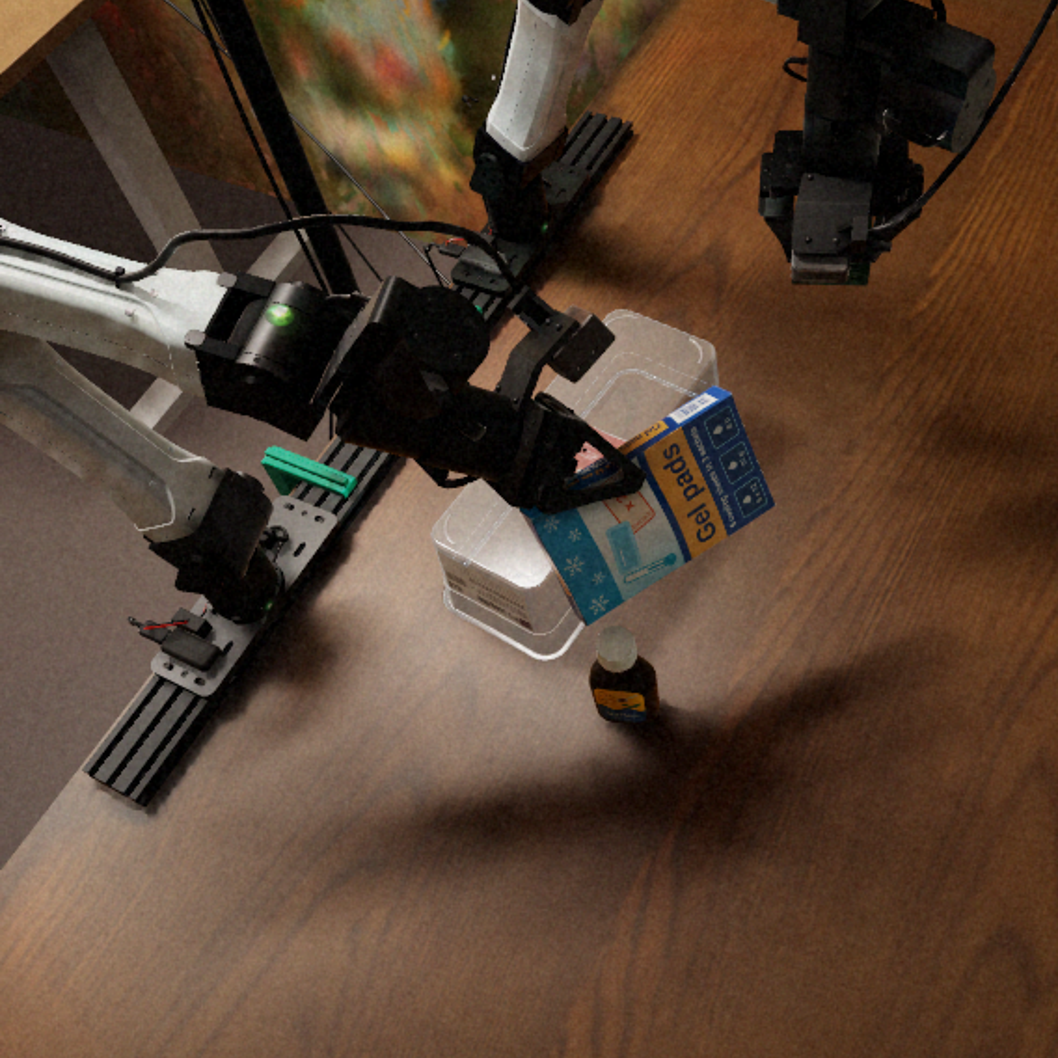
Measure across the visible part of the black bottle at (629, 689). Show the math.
Real size ≈ 5.2 cm
Edge pixels: (592, 695), (657, 686)
Apparent size = √((657 − 592)² + (695 − 686)²) = 66 px
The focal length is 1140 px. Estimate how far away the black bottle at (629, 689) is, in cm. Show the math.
Distance from the camera = focal length × real size ÷ apparent size = 1140 × 5.2 ÷ 66 = 89.8 cm
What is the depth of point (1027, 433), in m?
1.041
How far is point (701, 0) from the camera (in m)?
1.455
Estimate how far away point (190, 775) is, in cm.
95.0
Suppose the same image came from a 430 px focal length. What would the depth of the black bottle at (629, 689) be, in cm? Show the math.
Distance from the camera = focal length × real size ÷ apparent size = 430 × 5.2 ÷ 66 = 33.9 cm
